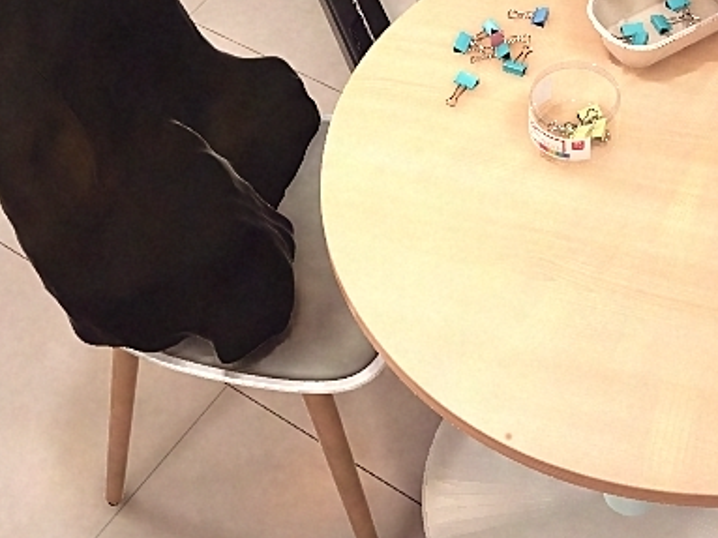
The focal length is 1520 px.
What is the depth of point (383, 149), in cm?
173.8
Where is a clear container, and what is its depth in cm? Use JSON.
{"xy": [565, 141], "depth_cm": 165.4}
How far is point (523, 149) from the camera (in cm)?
171.0
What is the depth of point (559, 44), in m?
1.812
